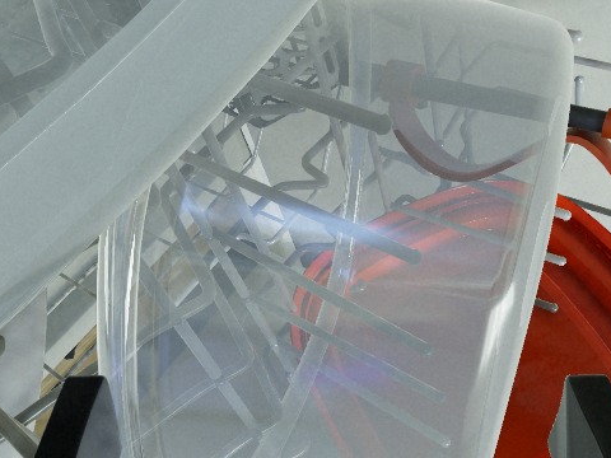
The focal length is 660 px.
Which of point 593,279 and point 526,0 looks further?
point 526,0

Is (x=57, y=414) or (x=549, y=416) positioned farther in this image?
(x=549, y=416)

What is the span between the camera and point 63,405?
0.117m

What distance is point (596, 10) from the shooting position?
454mm

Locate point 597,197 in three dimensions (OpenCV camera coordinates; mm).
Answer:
(259, -28, 579)

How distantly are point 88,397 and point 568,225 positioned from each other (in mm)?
272

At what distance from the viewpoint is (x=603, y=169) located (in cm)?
55.2

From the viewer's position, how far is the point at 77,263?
64.2 cm

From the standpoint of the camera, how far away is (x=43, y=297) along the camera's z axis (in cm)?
21.9

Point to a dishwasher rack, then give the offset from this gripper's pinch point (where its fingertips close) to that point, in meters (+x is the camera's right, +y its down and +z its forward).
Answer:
[64,276], offset (-0.196, 0.010, 0.381)

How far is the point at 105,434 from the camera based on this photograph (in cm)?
12.3

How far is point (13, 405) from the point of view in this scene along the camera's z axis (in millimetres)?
224

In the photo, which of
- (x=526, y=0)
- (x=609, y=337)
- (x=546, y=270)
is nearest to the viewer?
(x=609, y=337)

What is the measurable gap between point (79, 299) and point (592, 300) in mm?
478

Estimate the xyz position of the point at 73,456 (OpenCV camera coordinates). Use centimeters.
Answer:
(-3.8, 3.7, 10.8)

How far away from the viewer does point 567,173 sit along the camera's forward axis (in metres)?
0.582

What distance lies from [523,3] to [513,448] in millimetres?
342
